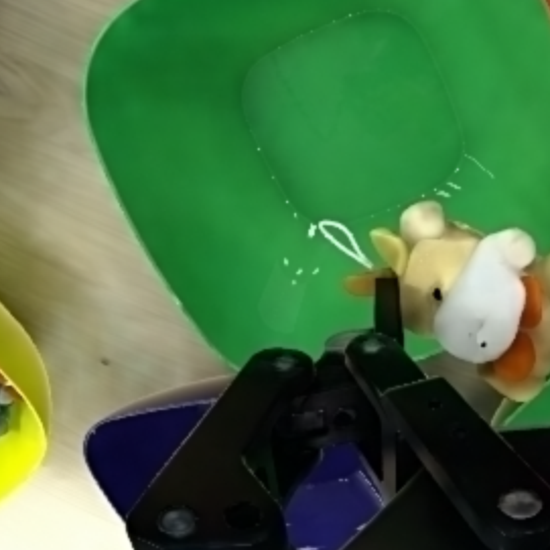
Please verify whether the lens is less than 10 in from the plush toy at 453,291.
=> Yes
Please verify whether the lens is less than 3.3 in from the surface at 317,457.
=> No
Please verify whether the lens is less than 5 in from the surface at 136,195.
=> No
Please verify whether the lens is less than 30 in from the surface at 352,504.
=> Yes
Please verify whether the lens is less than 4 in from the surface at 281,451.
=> No
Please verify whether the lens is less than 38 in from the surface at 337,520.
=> Yes
